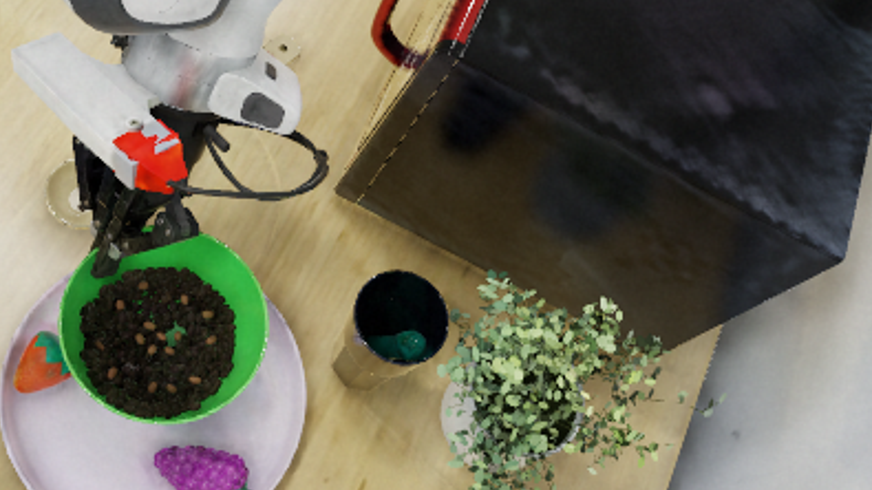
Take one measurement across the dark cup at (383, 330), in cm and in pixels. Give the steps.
Actual size ≈ 7.1 cm
Edge pixels: (353, 300), (419, 366)
Apparent size = √((419 - 353)² + (366 - 300)²) = 93 px
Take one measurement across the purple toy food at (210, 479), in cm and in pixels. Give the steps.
Actual size ≈ 7.1 cm
Edge pixels: (159, 469), (246, 487)
Apparent size = √((246 - 159)² + (487 - 469)²) = 89 px
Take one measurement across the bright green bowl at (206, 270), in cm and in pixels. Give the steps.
Actual size ≈ 15.8 cm
Edge pixels: (61, 347), (269, 316)
Apparent size = √((269 - 61)² + (347 - 316)²) = 210 px
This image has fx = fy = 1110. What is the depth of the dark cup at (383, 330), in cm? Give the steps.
Depth = focal length × actual size / apparent size = 1110 × 7.1 / 93 = 84.7 cm
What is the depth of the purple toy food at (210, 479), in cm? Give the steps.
Depth = focal length × actual size / apparent size = 1110 × 7.1 / 89 = 88.6 cm
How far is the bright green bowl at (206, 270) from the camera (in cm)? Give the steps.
Depth = focal length × actual size / apparent size = 1110 × 15.8 / 210 = 83.5 cm
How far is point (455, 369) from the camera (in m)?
0.82
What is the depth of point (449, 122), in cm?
85.1
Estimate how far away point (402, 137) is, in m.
0.90
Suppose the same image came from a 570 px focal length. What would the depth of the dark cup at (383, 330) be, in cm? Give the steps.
Depth = focal length × actual size / apparent size = 570 × 7.1 / 93 = 43.5 cm
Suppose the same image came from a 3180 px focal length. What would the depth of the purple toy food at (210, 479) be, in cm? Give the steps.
Depth = focal length × actual size / apparent size = 3180 × 7.1 / 89 = 253.7 cm
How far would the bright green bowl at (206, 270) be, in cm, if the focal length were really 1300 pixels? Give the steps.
Depth = focal length × actual size / apparent size = 1300 × 15.8 / 210 = 97.8 cm
